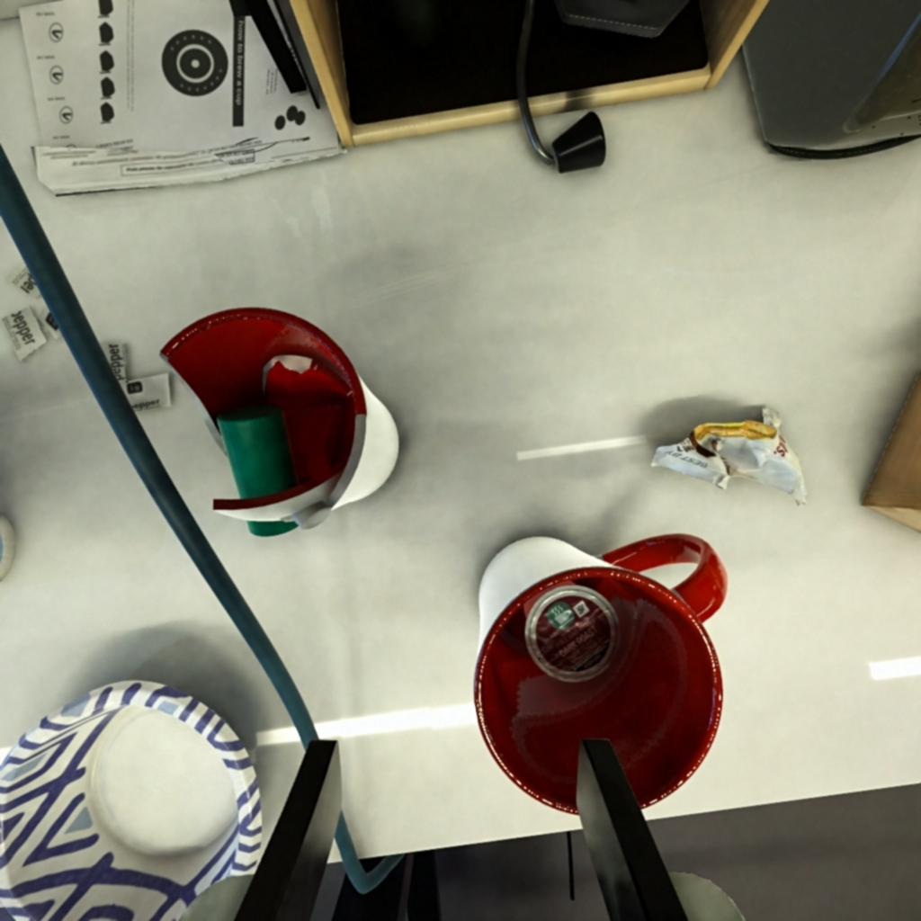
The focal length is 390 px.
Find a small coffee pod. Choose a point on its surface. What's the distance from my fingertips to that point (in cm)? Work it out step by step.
Where the fingertips would meet: pixel (462, 749), depth ≈ 10.9 cm
Small coffee pod: pixel (562, 637), depth ≈ 20.1 cm
Ahead = object depth - fingertip depth = 20.1 - 10.9 = 9.2 cm
Right of the fingertips ≈ 5.2 cm
Down from the fingertips ≈ 1.0 cm
Distance = sqrt(ahead^2 + right^2 + down^2) = sqrt(9.2^2 + 5.2^2 + 1.0^2) = 10.6 cm
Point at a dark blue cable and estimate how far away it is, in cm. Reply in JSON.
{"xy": [147, 457], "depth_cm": 14.3}
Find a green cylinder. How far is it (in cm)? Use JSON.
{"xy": [244, 444], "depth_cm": 17.4}
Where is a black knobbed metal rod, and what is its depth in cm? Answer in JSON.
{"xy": [585, 135], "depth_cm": 24.2}
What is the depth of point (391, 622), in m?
0.252
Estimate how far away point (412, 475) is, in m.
0.255
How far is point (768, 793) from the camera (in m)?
0.245
